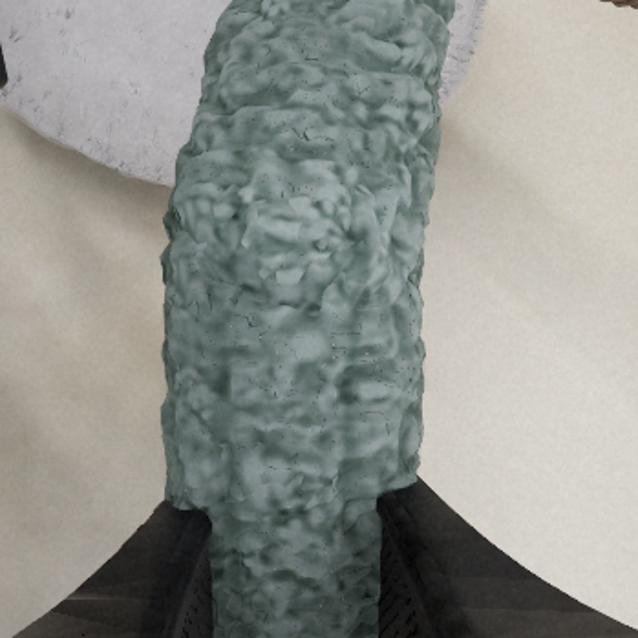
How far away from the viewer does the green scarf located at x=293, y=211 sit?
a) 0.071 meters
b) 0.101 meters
b
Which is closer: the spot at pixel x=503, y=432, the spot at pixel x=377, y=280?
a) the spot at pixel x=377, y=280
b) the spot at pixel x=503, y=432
a
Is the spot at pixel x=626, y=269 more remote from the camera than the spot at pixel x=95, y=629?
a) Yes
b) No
a
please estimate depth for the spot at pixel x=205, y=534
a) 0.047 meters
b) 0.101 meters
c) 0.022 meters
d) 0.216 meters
b
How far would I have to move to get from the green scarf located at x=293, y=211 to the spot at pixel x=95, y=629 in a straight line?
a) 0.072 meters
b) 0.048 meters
b
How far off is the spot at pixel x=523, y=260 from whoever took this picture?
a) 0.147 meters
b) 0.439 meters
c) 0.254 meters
c
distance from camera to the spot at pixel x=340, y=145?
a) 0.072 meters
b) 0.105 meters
b
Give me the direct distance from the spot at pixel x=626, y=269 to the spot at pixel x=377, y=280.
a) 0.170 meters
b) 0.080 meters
a
